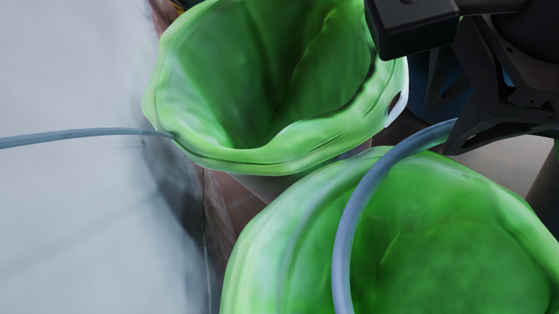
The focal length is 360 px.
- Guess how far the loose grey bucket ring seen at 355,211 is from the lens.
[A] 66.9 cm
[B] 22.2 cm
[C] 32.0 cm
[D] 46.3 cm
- [C]
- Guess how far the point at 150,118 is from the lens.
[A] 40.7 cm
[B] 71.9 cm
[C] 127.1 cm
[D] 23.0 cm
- [A]
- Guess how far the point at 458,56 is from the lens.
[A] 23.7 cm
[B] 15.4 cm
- [A]
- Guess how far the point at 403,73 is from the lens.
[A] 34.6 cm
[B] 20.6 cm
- [A]
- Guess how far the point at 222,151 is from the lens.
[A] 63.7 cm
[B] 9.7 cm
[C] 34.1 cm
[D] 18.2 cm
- [C]
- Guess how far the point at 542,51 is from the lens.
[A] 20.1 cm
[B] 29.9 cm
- [A]
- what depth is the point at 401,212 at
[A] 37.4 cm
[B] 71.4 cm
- [A]
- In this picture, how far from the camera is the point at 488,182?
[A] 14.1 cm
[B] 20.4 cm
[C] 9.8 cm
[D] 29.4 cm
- [D]
